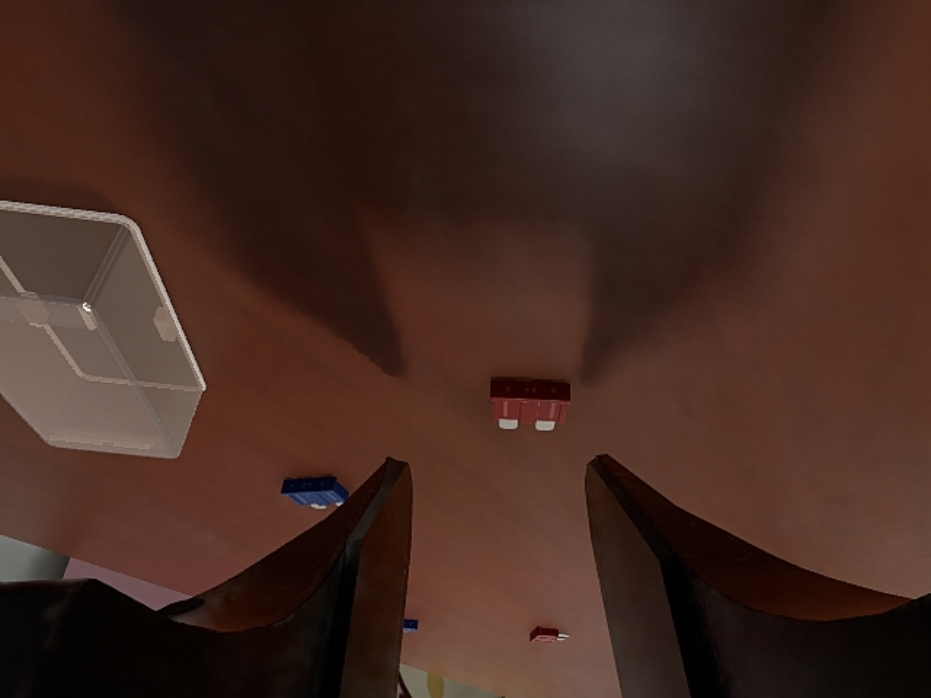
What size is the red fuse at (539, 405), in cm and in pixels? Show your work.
Real size ≈ 1.8 cm
Endpoints: (491, 404), (567, 406)
Size in pixels = √((567 - 491)² + (406 - 404)²) = 76 px
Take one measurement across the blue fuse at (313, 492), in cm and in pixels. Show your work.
Real size ≈ 2.1 cm
Endpoints: (282, 495), (347, 490)
Size in pixels = √((347 - 282)² + (495 - 490)²) = 65 px
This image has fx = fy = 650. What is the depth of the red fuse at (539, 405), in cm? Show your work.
Depth = focal length · real size / size in pixels = 650 · 1.8 / 76 = 15.4 cm
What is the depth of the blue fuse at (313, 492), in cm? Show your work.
Depth = focal length · real size / size in pixels = 650 · 2.1 / 65 = 21.0 cm
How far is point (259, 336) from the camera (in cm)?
15.0
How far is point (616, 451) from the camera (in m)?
0.186
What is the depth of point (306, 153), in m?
0.106
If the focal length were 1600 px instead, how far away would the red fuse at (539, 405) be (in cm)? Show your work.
Depth = focal length · real size / size in pixels = 1600 · 1.8 / 76 = 37.9 cm
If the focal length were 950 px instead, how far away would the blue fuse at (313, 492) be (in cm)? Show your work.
Depth = focal length · real size / size in pixels = 950 · 2.1 / 65 = 30.7 cm
